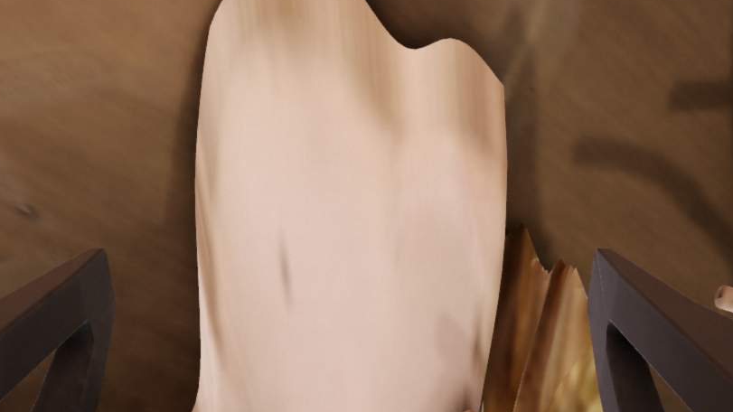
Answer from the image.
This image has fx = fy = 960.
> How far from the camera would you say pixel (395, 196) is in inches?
8.3
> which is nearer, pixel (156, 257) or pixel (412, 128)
pixel (412, 128)
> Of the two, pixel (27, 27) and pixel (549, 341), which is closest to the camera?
pixel (27, 27)
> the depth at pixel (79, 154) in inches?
8.7
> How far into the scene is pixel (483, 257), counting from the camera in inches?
8.5
